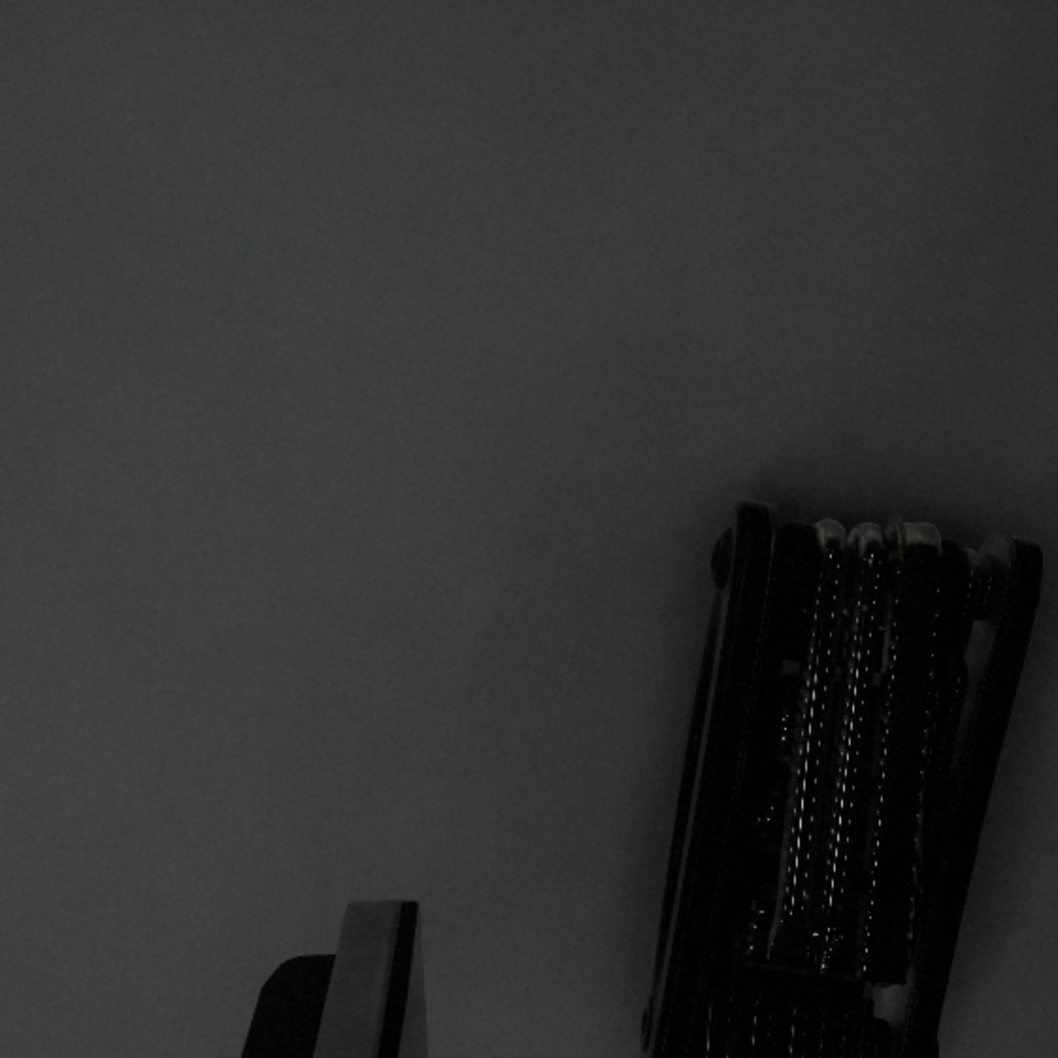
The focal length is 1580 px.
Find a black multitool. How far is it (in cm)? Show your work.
Position in the image: (855, 859)
Edge pixels: (675, 785), (980, 833)
Size in the image = √((980 - 675)² + (833 - 785)²) = 309 px
True size ≈ 4.5 cm
Distance = focal length × true size / size in the image = 1580 × 4.5 / 309 = 23.0 cm
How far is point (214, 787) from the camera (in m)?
0.250
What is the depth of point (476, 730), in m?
0.247
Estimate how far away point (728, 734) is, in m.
0.220
